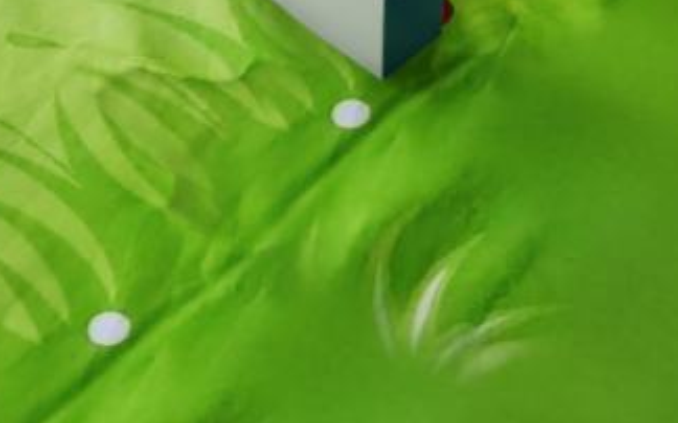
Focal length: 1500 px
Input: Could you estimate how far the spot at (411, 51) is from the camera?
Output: Maybe 15.7 inches.
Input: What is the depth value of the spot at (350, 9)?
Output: It's 15.2 inches away.
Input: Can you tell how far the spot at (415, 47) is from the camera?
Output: Close to 15.7 inches.
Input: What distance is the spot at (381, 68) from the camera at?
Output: Depth: 15.5 inches.
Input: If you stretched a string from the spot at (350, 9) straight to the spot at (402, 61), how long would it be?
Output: It comes to 0.9 inches.
